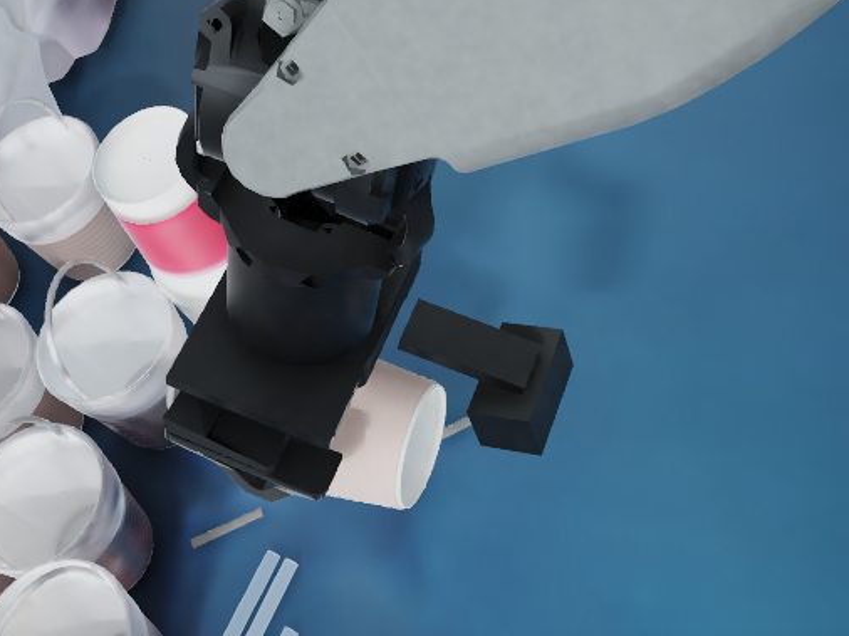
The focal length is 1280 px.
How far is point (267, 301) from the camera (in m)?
0.443
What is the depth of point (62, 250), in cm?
71.2
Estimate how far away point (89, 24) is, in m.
0.818
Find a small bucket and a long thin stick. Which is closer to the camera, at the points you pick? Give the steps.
Small bucket: pixel (123, 339), depth: about 68.1 cm
Long thin stick: pixel (262, 618), depth: about 60.0 cm
Comparison: 60.0 < 68.1
Closer: long thin stick
